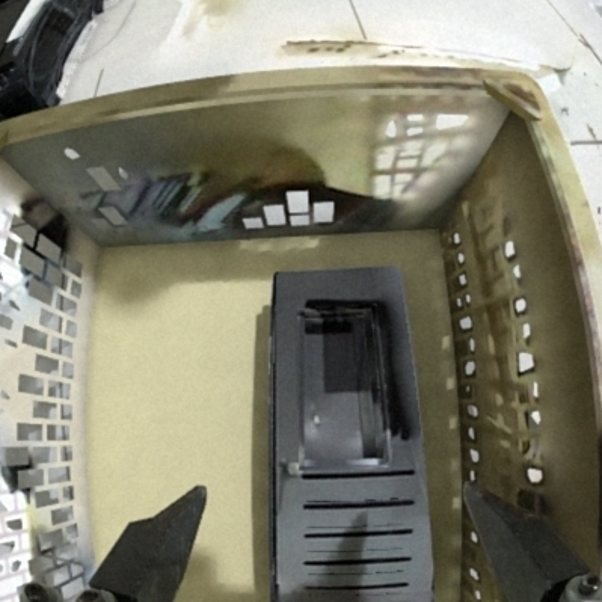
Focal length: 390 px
What distance is the spot at 325,469 from the camera at? Reply in plain English.
=> The spot at 325,469 sits about 19.8 centimeters away.
What distance is the spot at 433,181 from the camera at? Reply in plain English.
=> The spot at 433,181 sits about 21.8 centimeters away.
What distance is the spot at 221,187 from the camera at? Reply in plain English.
=> The spot at 221,187 sits about 22.1 centimeters away.
What distance is the spot at 468,580 from the camera at? Reply in plain English.
=> The spot at 468,580 sits about 19.9 centimeters away.
What distance is the spot at 284,578 from the camera at? Reply in plain English.
=> The spot at 284,578 sits about 17.9 centimeters away.
